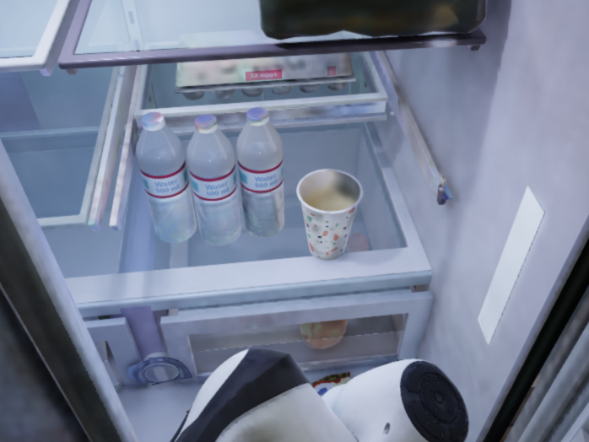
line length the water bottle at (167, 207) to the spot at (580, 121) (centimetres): 53.9
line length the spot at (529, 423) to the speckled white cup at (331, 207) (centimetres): 38.9
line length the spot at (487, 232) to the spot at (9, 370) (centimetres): 47.0
